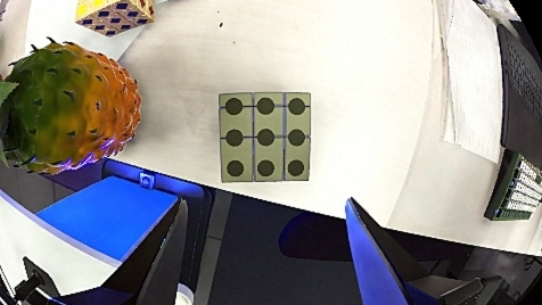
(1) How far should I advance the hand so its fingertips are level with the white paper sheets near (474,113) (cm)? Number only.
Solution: 11.1
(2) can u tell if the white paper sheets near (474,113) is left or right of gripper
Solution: right
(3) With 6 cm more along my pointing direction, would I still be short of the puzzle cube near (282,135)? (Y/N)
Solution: N
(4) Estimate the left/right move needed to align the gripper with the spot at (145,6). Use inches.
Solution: left by 4.0
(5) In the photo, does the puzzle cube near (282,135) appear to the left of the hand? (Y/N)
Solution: N
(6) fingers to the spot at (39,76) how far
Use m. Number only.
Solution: 0.147
